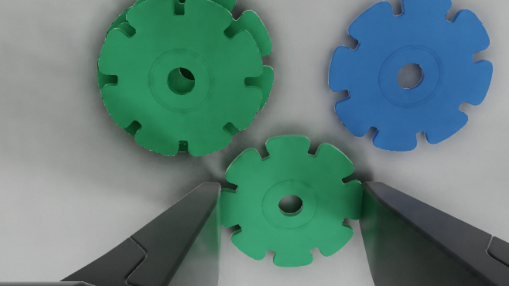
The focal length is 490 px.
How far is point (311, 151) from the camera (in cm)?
10.9
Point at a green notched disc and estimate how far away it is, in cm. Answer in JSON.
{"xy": [256, 214], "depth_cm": 11.1}
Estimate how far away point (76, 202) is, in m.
0.114
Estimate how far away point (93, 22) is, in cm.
9.9
